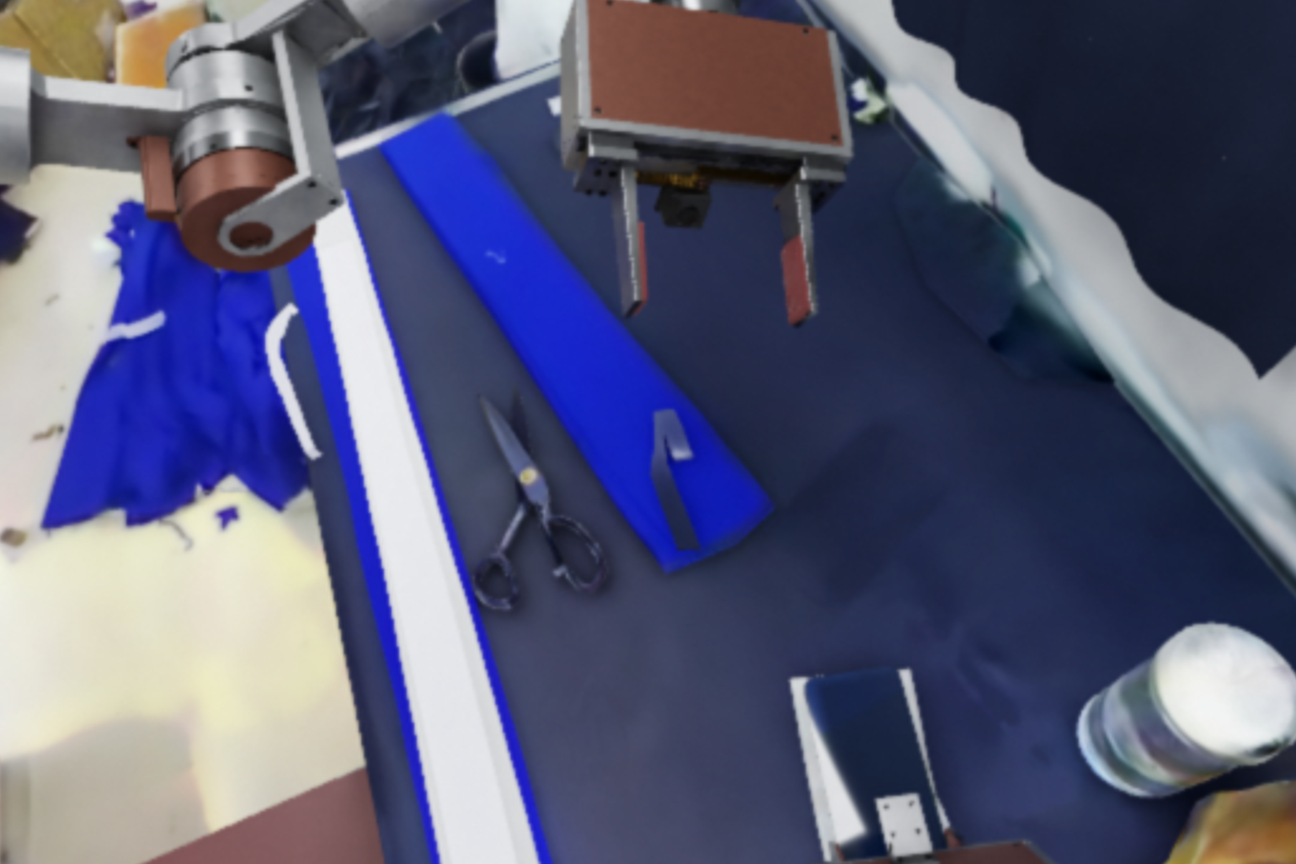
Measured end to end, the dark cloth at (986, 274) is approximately 29.4 centimeters.
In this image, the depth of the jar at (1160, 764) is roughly 60.8 centimeters.
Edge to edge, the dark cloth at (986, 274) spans 9.1 centimeters.
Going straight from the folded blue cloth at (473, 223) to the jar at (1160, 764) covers 84.3 centimeters.
